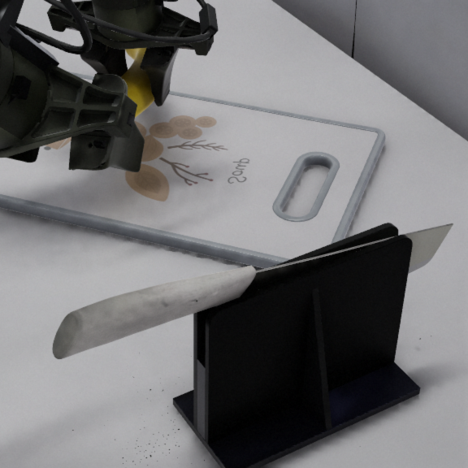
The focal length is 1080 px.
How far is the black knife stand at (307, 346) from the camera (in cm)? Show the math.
Physical size: about 17.4 cm
Endpoints: (175, 408), (403, 303)
Apparent size = sqrt((403 - 175)^2 + (408 - 303)^2) = 251 px
Distance = focal length * physical size / apparent size = 1080 * 17.4 / 251 = 74.9 cm
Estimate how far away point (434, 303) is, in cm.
84.7
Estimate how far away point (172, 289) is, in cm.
64.0
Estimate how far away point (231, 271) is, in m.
0.66
